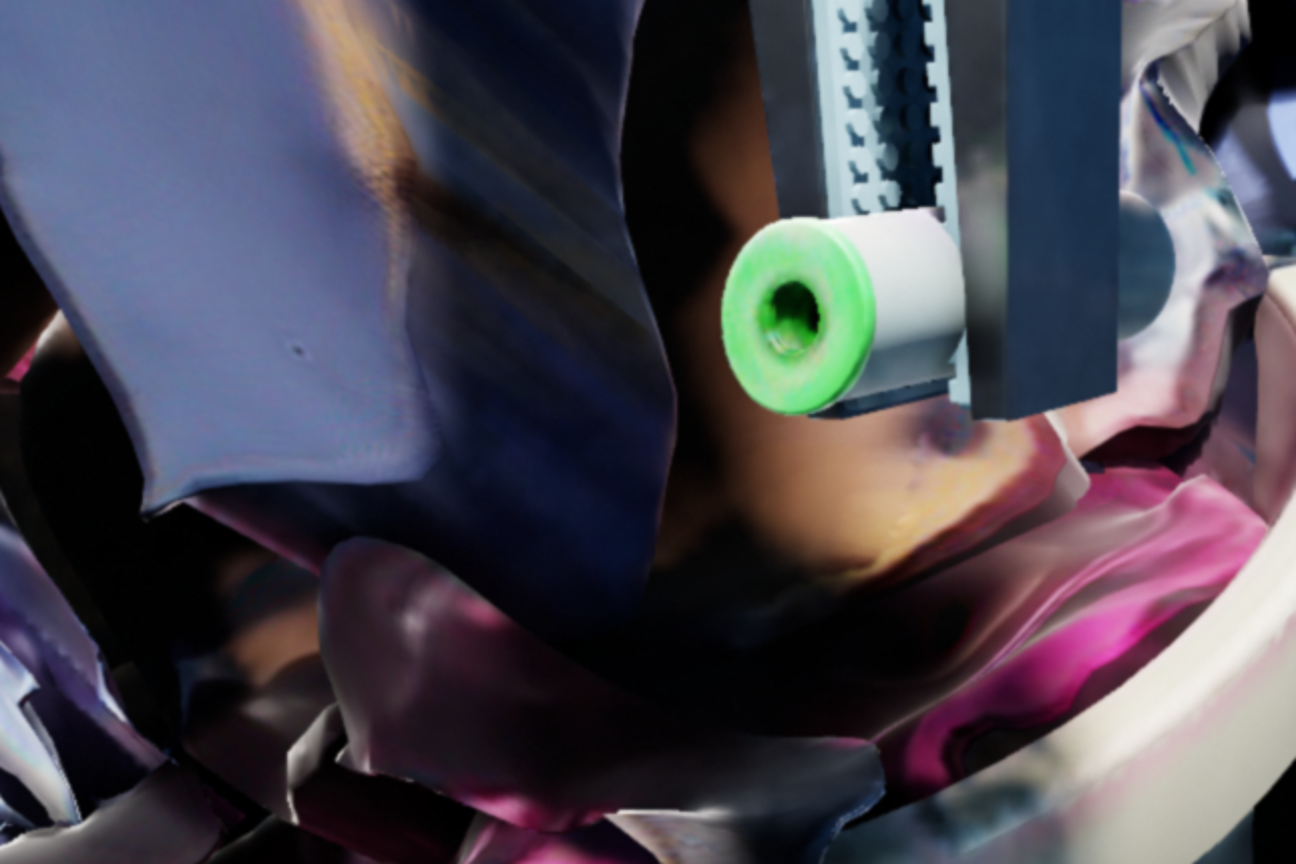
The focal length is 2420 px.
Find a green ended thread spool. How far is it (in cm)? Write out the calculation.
Position in the image: (897, 280)
Opposite edges: (721, 322), (964, 303)
Apparent size = √((964 - 721)² + (322 - 303)²) = 244 px
True size ≈ 2.6 cm
Distance from the camera = focal length × true size / apparent size = 2420 × 2.6 / 244 = 25.8 cm
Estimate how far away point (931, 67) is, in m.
0.258
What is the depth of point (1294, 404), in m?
0.535
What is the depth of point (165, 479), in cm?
37.1
